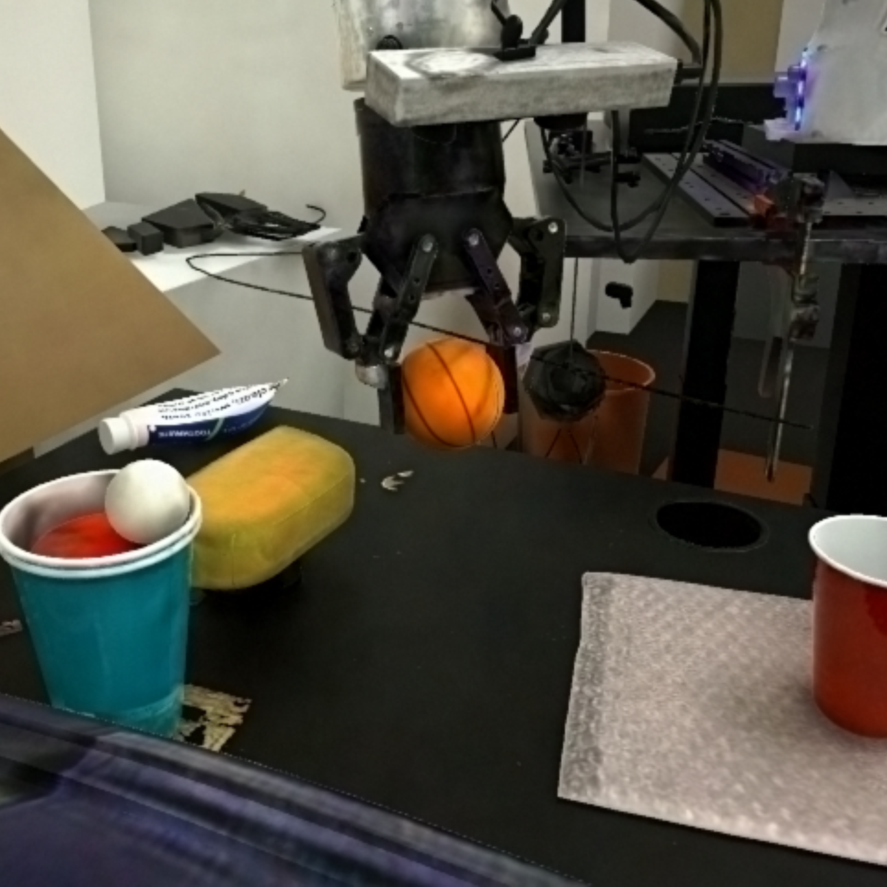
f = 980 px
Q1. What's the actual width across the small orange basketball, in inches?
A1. 2.1 inches

